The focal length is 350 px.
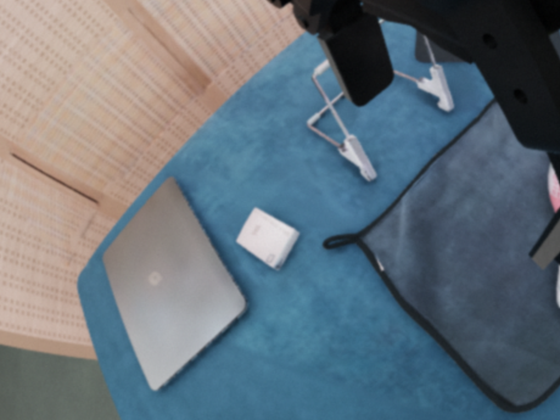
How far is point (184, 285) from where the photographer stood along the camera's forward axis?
0.492 metres

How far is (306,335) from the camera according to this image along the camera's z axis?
396 millimetres

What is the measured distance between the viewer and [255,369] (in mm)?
408

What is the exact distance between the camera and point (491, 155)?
36.2cm

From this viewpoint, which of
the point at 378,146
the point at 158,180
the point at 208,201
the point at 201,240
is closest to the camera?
the point at 378,146

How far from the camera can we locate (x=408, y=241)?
0.374 m

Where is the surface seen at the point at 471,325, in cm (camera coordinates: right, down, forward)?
(19.6, 12.0, 30.8)

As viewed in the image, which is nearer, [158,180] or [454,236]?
[454,236]

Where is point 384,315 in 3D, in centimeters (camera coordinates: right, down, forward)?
(11.4, 11.8, 36.2)

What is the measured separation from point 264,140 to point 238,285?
8.98 inches

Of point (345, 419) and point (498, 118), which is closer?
point (345, 419)

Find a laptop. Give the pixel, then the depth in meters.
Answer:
(163, 239), 0.548 meters

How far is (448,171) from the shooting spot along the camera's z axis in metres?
0.382

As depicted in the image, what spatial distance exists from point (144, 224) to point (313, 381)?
0.391 m

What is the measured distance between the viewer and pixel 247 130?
56.9cm

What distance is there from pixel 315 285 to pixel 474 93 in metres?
0.337

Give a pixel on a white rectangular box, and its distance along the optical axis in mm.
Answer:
(258, 238), 454 mm

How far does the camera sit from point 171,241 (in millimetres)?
537

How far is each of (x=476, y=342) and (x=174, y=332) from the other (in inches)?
15.57
